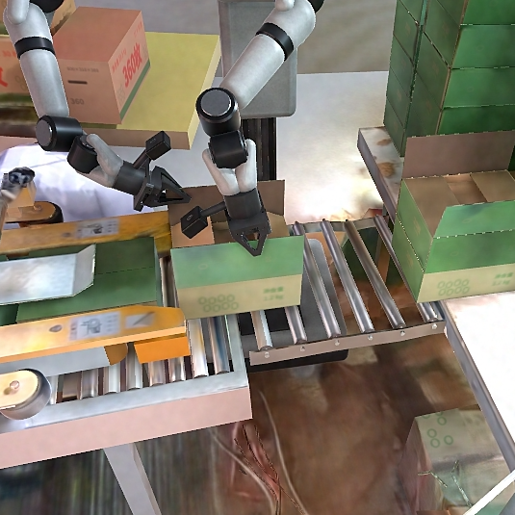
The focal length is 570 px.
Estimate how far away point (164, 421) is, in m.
1.02
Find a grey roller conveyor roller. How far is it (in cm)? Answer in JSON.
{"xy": [311, 268], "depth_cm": 125.2}
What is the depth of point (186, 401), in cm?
100.2
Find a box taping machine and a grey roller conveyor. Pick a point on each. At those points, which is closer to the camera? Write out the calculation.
Box taping machine: at (31, 354), depth ≈ 94.8 cm
Grey roller conveyor: at (329, 343), depth ≈ 111.5 cm
Depths: 94.8 < 111.5
Closer to the camera: box taping machine
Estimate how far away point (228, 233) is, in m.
1.19
